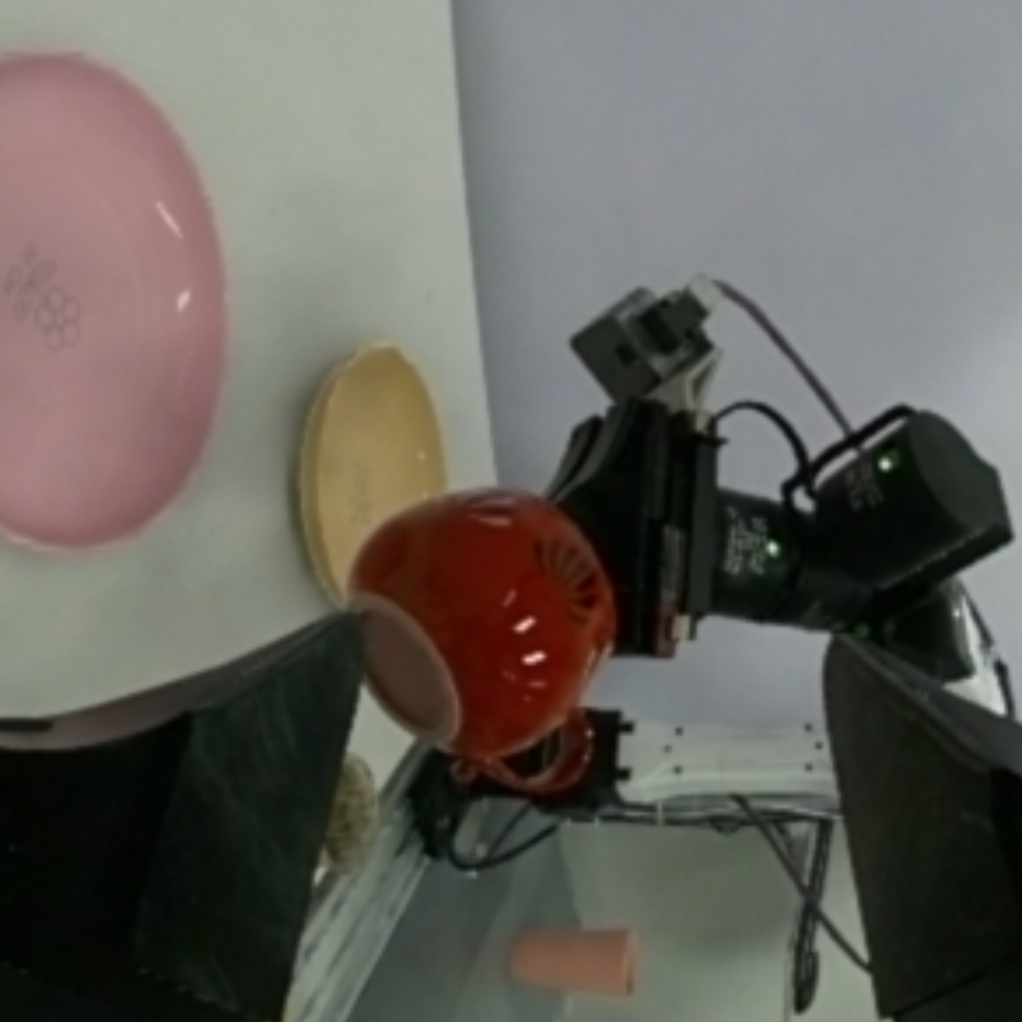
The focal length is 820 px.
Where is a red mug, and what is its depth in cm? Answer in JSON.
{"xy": [491, 586], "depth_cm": 21.6}
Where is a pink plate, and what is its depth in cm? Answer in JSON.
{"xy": [43, 327], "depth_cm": 26.8}
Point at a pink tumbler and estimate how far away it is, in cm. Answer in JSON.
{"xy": [589, 953], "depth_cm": 73.9}
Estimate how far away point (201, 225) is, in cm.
34.7
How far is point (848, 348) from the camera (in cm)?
83.2
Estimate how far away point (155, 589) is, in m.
0.338
